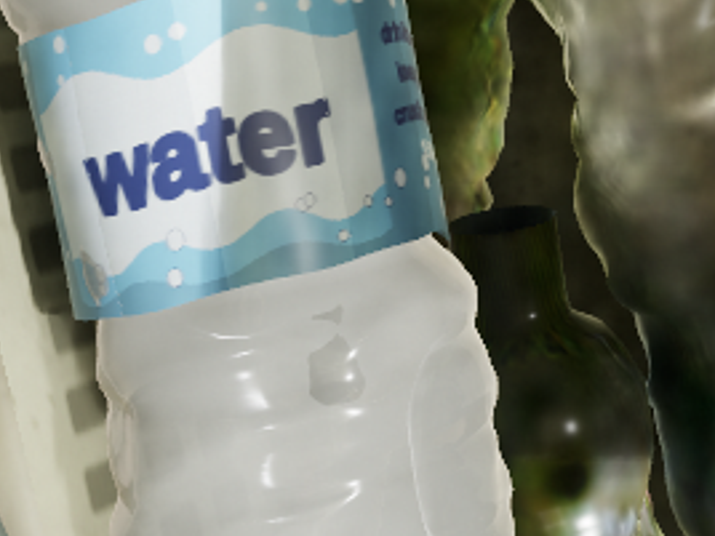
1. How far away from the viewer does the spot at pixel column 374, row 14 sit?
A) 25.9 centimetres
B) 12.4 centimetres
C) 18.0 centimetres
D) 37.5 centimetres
D)
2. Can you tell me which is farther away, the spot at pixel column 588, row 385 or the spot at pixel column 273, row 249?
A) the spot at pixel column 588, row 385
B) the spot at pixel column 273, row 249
A)
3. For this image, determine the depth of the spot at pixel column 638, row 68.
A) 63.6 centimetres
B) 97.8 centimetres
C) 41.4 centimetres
C)
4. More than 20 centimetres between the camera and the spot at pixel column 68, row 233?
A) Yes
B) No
A)
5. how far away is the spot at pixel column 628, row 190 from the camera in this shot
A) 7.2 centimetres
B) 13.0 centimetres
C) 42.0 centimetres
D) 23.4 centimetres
C)
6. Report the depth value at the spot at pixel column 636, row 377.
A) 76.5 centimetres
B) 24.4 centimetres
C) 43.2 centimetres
C)
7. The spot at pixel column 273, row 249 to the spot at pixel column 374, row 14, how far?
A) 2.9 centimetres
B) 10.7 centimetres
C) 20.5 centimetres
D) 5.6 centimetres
D)
